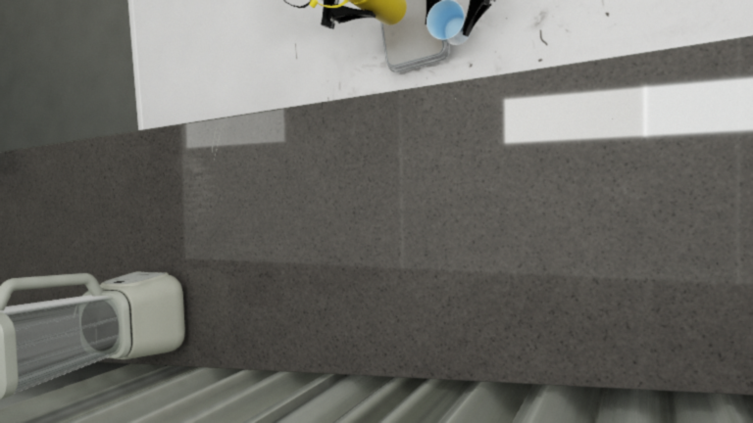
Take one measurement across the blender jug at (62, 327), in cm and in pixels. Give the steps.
True size ≈ 20.7 cm
Opposite edges: (59, 275), (66, 372)
Size in pixels = √((66 − 59)² + (372 − 275)²) = 97 px
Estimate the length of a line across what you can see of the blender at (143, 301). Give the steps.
True size ≈ 21.5 cm
Opposite edges: (137, 272), (156, 354)
Size in pixels = √((156 − 137)² + (354 − 272)²) = 84 px
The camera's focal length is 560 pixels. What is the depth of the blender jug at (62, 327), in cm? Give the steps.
Distance = focal length × true size / size in pixels = 560 × 20.7 / 97 = 119.5 cm
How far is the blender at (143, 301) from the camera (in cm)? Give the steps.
Distance = focal length × true size / size in pixels = 560 × 21.5 / 84 = 143.3 cm
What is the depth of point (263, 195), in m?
1.32
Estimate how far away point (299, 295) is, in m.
1.28
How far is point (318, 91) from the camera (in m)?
1.35
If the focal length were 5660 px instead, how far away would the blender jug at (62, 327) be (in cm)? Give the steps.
Distance = focal length × true size / size in pixels = 5660 × 20.7 / 97 = 1207.9 cm
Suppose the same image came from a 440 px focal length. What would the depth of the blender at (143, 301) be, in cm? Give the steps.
Distance = focal length × true size / size in pixels = 440 × 21.5 / 84 = 112.6 cm
